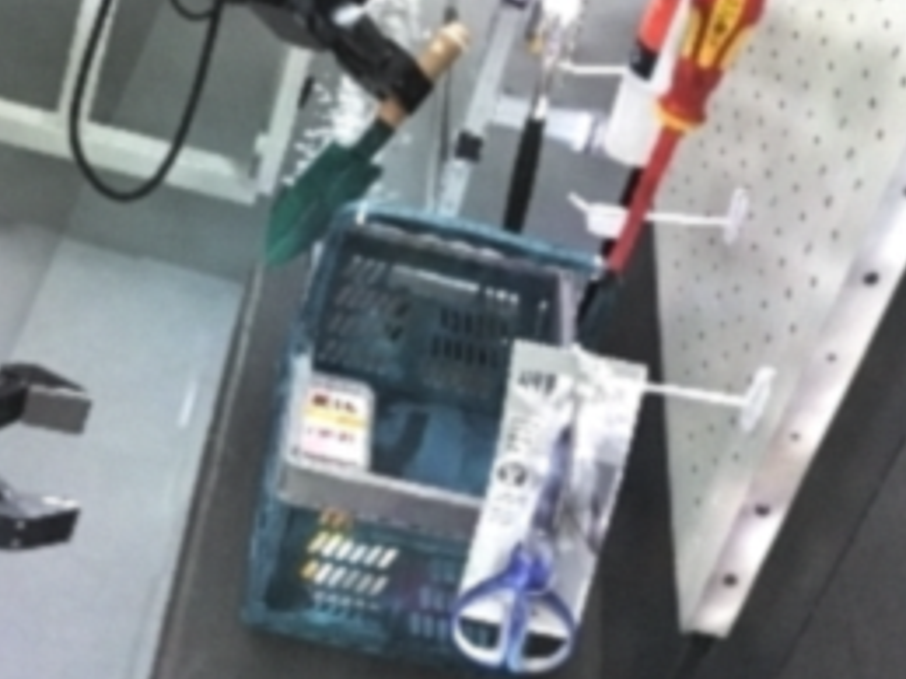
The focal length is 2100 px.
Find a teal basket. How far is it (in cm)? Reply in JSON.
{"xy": [435, 463], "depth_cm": 160.6}
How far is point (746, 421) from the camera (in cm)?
107.6
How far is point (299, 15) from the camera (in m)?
1.401
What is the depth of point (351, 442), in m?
1.577
